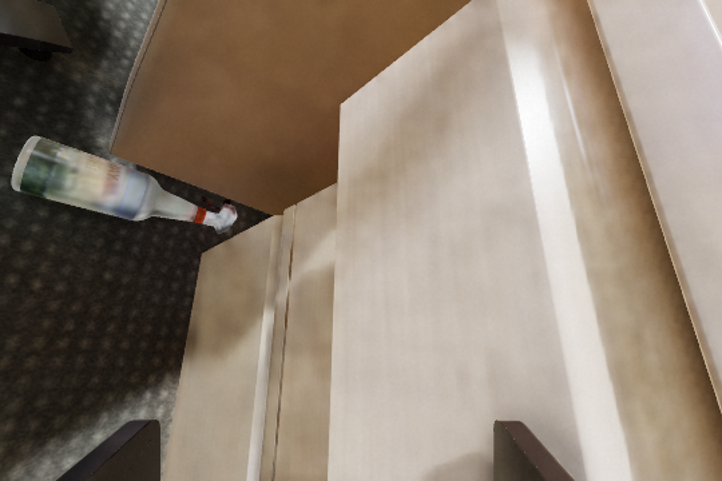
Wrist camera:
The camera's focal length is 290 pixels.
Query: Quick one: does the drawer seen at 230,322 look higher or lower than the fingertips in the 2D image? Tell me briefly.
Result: The drawer seen at 230,322 is higher in the 2D image.
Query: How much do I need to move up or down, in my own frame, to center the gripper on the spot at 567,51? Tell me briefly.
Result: 123 mm up relative to the gripper axis.
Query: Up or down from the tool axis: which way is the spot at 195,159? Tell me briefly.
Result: It's up.
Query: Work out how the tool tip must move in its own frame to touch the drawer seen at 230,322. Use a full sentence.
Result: You'd move 154 mm to the left, 52 mm down and 287 mm forward.
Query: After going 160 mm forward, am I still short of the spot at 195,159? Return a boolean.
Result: true
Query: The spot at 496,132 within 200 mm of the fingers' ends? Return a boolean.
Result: true
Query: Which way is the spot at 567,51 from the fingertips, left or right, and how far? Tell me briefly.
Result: Approximately 84 mm to the right.
